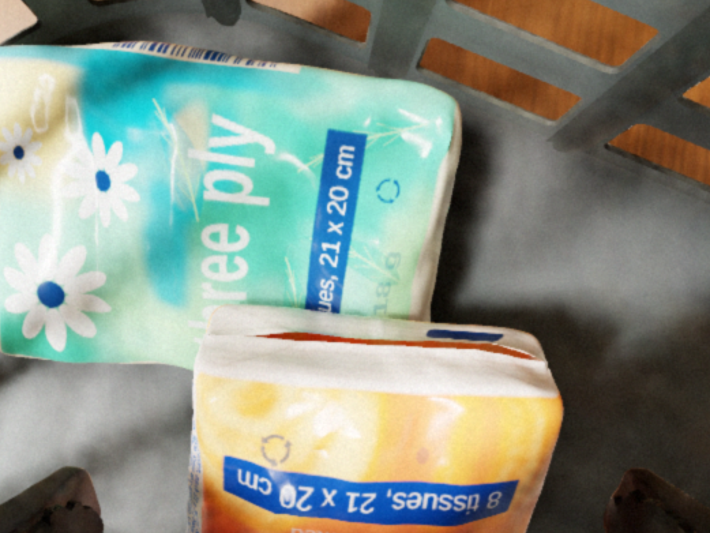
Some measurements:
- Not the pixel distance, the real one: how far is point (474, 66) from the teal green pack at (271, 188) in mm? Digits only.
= 88
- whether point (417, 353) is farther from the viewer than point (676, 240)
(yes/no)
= no
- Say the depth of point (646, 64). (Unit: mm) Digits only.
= 93
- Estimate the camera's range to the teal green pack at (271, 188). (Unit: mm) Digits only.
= 102
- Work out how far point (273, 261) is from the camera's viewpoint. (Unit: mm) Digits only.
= 107
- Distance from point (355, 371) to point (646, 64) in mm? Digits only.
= 57
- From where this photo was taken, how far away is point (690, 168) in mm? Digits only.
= 172
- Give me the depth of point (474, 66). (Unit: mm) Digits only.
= 169
